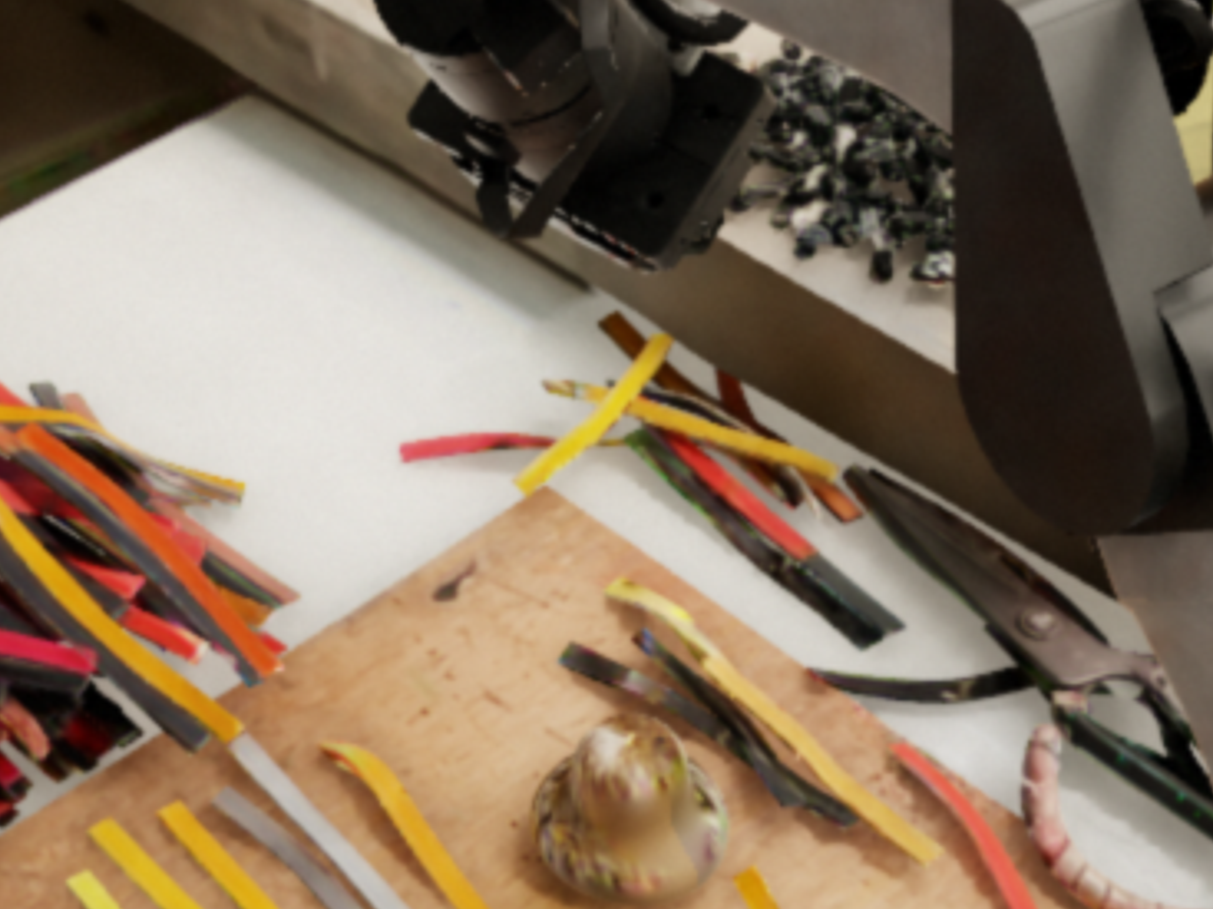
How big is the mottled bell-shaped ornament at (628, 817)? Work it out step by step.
Physical size: about 5.8 cm
Edge pixels: (568, 757), (700, 888)
Size in the image = sqrt((700 - 568)^2 + (888 - 757)^2) = 186 px
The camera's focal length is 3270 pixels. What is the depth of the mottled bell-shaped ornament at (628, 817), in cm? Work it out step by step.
Depth = focal length * physical size / size in the image = 3270 * 5.8 / 186 = 102.0 cm
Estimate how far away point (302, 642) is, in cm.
109.9
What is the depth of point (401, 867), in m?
1.032
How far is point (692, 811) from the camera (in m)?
1.025
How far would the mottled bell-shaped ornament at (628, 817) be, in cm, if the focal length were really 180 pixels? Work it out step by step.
Depth = focal length * physical size / size in the image = 180 * 5.8 / 186 = 5.6 cm
